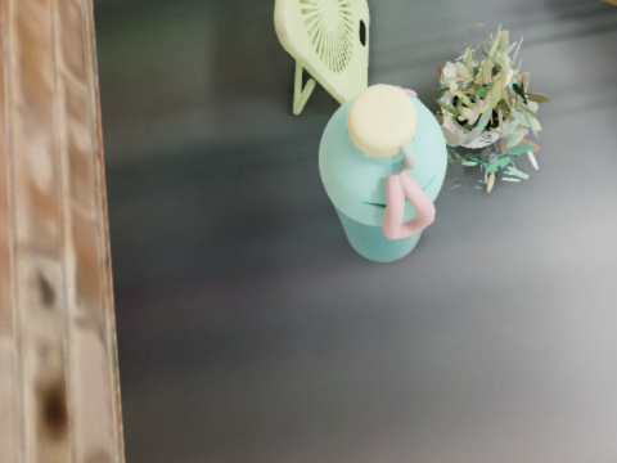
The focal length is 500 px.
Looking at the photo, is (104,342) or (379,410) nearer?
(379,410)

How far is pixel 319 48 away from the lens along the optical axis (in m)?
0.433

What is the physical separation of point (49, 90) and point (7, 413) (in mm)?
295

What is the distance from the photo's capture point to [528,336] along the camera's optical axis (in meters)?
0.464

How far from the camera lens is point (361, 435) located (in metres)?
0.472

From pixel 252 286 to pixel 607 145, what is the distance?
386mm

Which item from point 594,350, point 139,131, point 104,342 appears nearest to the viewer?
point 594,350

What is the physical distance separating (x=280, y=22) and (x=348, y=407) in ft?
1.133

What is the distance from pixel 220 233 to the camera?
20.86 inches

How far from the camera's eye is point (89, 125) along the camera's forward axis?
0.565m

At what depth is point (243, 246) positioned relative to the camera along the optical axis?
1.718 ft

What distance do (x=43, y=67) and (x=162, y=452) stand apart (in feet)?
1.266

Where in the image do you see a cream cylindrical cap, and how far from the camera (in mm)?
[374,127], 236 mm

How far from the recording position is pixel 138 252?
540 mm

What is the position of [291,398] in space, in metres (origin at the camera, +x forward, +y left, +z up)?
(0.488, 0.016, -0.161)

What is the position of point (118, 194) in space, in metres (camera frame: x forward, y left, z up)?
(0.555, 0.202, 0.039)

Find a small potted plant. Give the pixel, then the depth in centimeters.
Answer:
[481, 122], 44.8 centimeters

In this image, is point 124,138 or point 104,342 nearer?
point 104,342

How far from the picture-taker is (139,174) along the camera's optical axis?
556 millimetres
